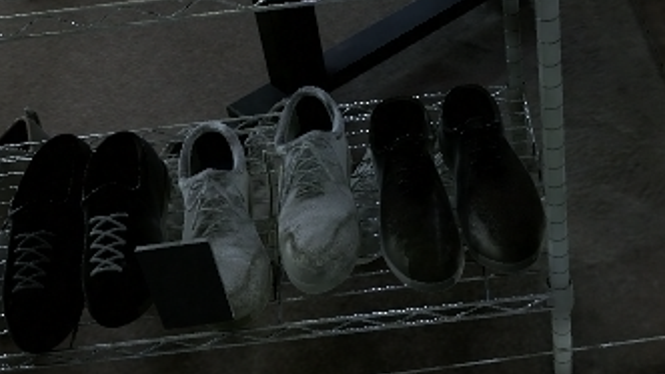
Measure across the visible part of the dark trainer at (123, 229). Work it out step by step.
Physical size: about 9.7 cm
Edges: (86, 229), (165, 229)
Size in the image = 165 - 86 = 79 px
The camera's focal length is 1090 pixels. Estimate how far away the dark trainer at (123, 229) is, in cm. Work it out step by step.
Distance = focal length * physical size / size in the image = 1090 * 9.7 / 79 = 133.8 cm
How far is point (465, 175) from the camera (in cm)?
130.0
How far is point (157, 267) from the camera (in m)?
1.116
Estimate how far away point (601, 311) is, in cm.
139.0
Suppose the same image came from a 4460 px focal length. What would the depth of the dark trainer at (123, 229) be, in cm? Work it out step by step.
Distance = focal length * physical size / size in the image = 4460 * 9.7 / 79 = 547.6 cm
